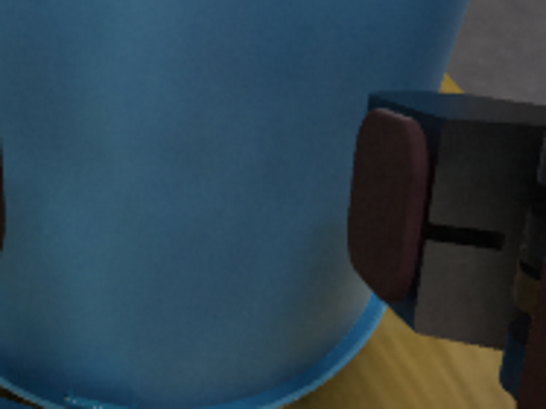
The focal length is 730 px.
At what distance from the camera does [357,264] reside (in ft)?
0.455

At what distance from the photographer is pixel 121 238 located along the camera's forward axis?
0.607 ft

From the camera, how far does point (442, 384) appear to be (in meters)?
0.276

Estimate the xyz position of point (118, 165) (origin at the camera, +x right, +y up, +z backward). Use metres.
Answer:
(-0.036, 0.009, -0.170)

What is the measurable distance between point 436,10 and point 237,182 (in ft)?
0.190

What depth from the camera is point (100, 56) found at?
0.498 feet

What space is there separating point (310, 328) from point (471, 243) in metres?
0.134

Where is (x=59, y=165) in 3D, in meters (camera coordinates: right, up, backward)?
(-0.051, 0.010, -0.172)

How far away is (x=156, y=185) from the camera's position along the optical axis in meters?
0.174

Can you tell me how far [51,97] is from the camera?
160mm

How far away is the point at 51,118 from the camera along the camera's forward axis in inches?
6.46

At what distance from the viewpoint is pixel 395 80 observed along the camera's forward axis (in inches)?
7.19

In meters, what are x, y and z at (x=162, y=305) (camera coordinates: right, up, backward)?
(-0.032, -0.028, -0.203)

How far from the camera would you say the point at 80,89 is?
0.157m
